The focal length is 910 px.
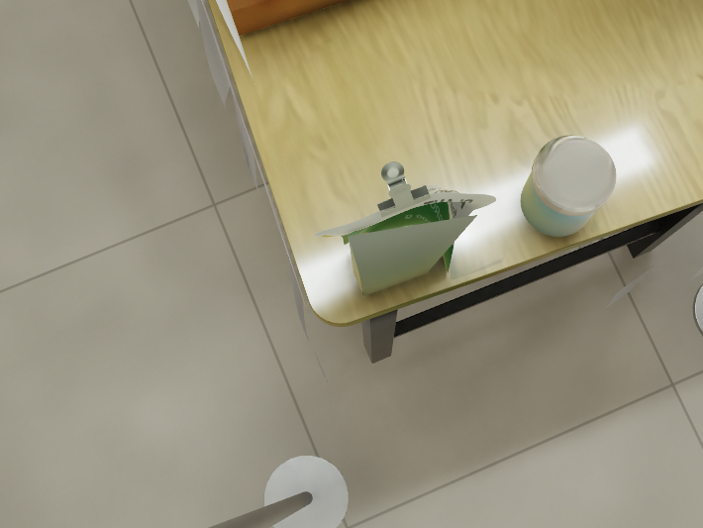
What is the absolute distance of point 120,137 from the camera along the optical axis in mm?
1639

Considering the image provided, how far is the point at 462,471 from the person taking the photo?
149.6cm

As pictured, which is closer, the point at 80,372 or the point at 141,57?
the point at 80,372

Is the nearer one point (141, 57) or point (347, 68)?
point (347, 68)

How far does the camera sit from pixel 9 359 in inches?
61.31

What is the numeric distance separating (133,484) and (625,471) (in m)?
0.82

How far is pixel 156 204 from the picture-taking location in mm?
1610

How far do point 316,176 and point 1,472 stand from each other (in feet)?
3.18

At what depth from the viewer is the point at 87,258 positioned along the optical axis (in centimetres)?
159.2

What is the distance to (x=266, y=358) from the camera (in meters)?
1.55

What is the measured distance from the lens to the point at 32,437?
1.53 m

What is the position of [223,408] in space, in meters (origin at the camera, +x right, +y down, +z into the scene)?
(-0.216, 0.243, 1.529)

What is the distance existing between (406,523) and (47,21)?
3.607ft

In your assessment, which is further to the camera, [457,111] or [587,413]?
[587,413]

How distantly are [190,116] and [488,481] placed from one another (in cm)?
82.3

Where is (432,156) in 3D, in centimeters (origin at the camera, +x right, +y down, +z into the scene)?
(7.5, -9.9, 83.9)

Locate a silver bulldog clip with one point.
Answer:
(390, 170)

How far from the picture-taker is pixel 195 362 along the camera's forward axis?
60.93 inches
